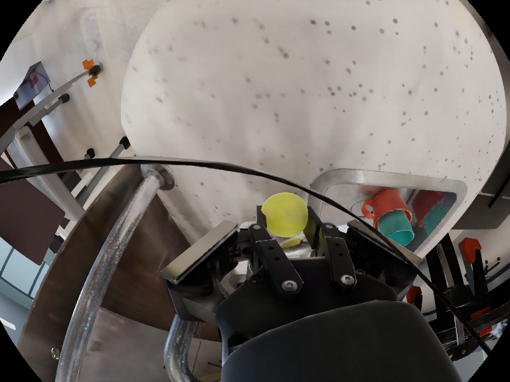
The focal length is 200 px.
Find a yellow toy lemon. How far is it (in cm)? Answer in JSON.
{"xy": [293, 220], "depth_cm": 14.0}
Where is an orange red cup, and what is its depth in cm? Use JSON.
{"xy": [379, 207], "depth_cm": 22.1}
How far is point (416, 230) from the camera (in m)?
0.21
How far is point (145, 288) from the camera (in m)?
0.19
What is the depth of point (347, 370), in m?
0.02
